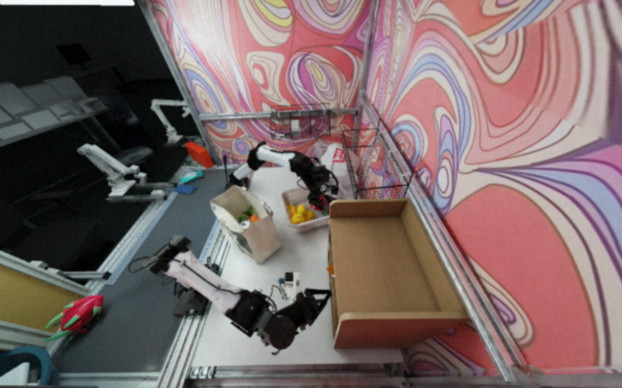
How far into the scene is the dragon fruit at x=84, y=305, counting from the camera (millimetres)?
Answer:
Estimated at 692 mm.
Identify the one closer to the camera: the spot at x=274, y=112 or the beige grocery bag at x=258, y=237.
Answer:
the beige grocery bag at x=258, y=237
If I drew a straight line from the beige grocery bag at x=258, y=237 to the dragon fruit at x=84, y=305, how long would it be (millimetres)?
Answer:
They're about 667 mm apart.
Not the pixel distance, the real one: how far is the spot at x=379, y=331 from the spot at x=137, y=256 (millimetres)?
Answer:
1124 mm
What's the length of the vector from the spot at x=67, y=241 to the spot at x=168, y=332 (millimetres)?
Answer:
Approximately 1374 mm.
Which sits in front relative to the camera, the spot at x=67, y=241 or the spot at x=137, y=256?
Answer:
The spot at x=137, y=256 is nearer the lens.
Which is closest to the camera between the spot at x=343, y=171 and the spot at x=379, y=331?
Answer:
It looks like the spot at x=379, y=331 is nearer.
